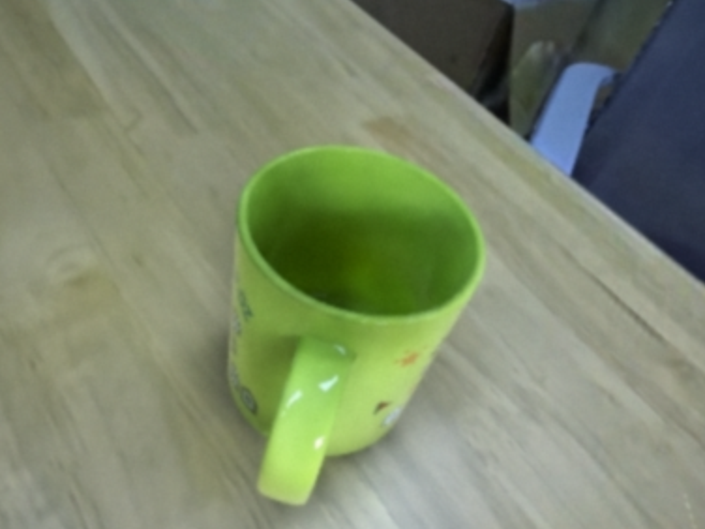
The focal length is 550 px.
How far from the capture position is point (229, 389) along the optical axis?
23.8 centimetres

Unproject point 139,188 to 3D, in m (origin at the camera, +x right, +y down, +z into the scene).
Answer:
(-0.121, -0.043, 0.312)

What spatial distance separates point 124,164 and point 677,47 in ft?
1.716

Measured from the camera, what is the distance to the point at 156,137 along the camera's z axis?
1.132ft

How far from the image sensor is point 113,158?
1.063ft

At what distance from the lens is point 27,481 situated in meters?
0.196

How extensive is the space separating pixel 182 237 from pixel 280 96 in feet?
0.528

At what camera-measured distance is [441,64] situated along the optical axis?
1.261 meters

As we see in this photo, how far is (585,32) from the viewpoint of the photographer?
1.299m

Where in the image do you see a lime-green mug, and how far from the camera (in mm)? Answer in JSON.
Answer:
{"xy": [338, 291], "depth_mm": 271}

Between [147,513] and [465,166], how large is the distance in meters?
0.300

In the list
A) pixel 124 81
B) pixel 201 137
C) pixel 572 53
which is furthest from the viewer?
pixel 572 53

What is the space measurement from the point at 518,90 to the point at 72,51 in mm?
996

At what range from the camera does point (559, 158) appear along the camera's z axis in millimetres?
489

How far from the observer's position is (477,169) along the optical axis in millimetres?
395

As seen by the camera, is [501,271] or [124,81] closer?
[501,271]

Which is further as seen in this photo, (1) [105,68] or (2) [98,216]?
(1) [105,68]

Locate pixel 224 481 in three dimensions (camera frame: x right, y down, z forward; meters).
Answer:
(-0.051, 0.085, 0.211)
